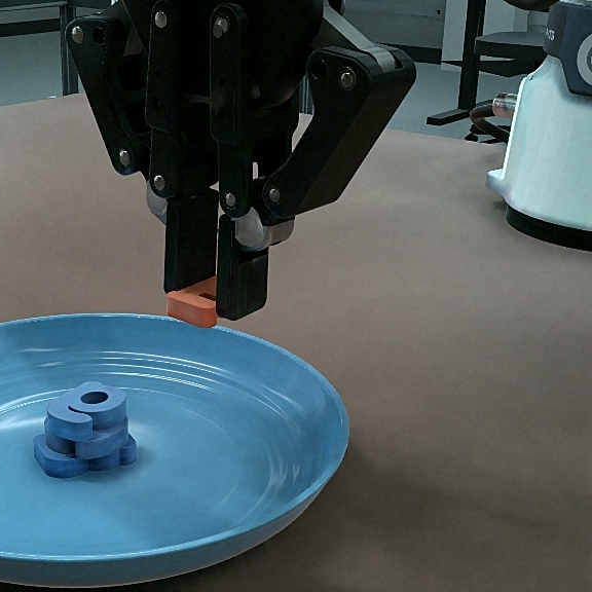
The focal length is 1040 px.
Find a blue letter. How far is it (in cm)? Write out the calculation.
Pixel: (97, 398)
Edges: (50, 431), (123, 391)
Size in the image = sqrt((123 - 50)^2 + (431 - 391)^2) = 83 px
Real size ≈ 3.4 cm
Distance = focal length * real size / size in the image = 1040 * 3.4 / 83 = 42.6 cm
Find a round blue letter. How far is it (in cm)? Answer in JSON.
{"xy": [119, 432], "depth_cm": 39.8}
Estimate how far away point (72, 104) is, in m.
1.177
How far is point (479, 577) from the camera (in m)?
0.351
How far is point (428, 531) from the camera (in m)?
0.377
